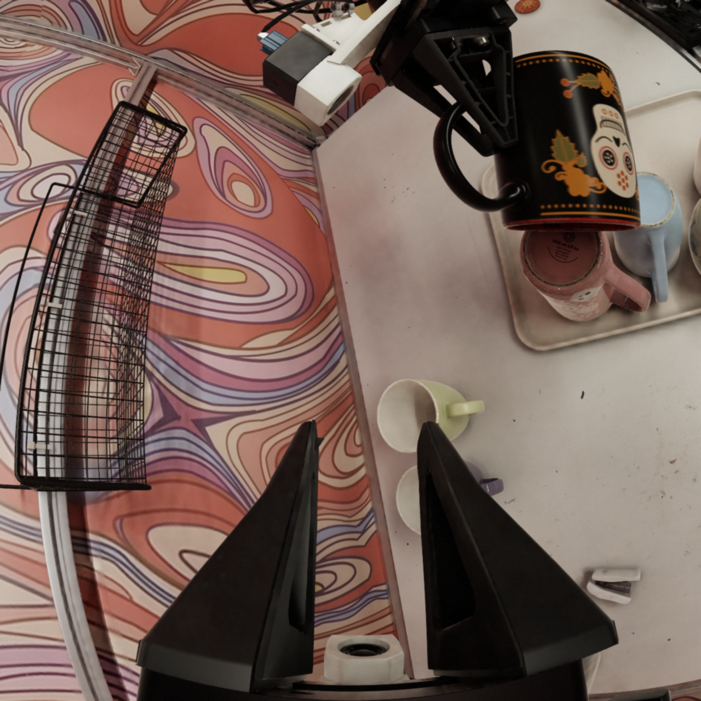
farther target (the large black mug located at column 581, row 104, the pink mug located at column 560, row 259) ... The pink mug
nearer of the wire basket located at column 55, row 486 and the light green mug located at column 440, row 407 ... The wire basket
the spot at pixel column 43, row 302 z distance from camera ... 27.0cm
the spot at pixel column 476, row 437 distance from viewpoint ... 42.8cm
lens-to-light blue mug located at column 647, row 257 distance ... 25.1cm
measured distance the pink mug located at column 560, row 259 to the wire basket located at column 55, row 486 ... 40.1cm
